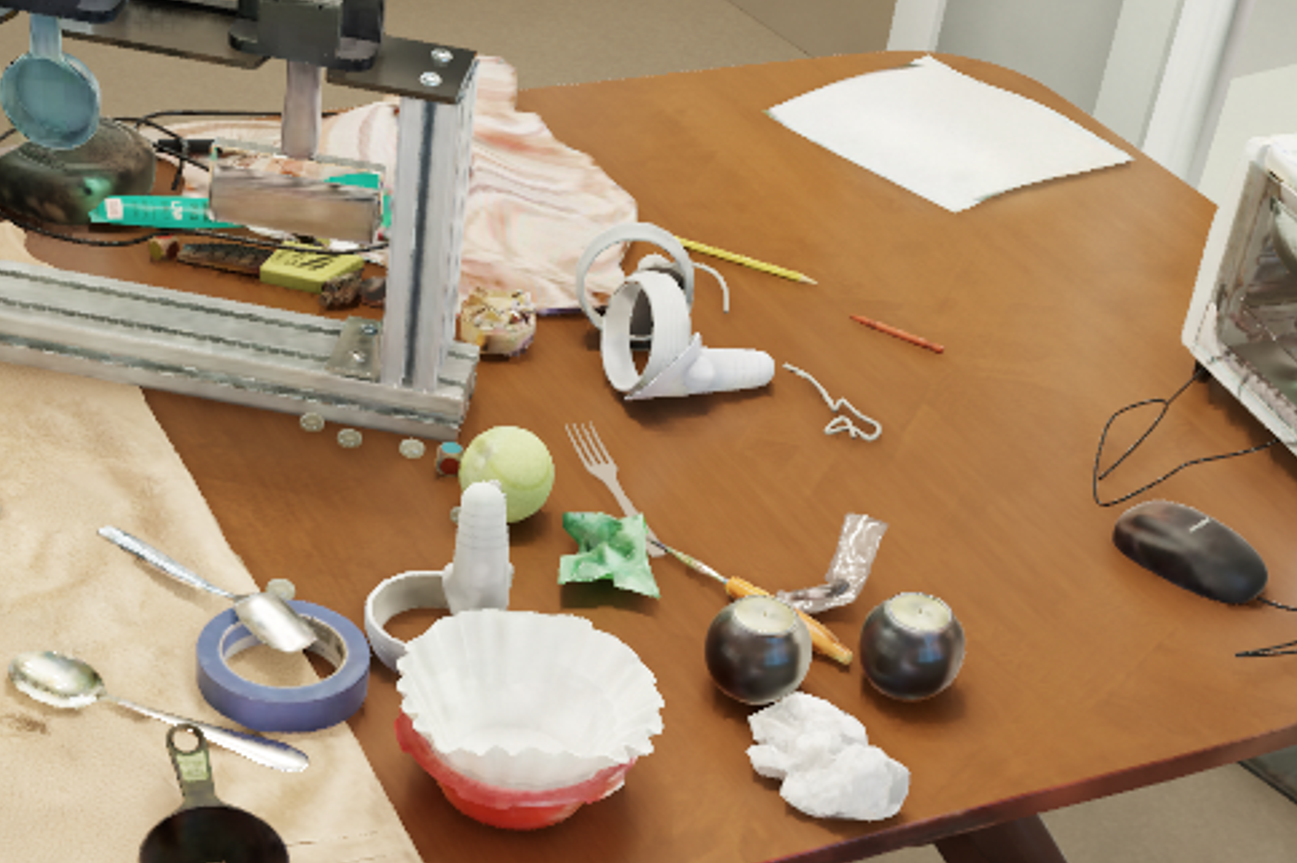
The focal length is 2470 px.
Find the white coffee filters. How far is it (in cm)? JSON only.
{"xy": [550, 682], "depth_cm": 151.8}
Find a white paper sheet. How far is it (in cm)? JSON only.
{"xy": [968, 154], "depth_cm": 224.3}
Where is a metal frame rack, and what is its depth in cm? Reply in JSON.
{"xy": [438, 81], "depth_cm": 164.1}
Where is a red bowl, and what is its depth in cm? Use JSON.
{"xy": [497, 813], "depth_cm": 144.9}
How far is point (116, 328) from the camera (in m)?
1.791
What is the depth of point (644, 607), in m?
1.659
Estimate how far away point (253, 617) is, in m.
1.548
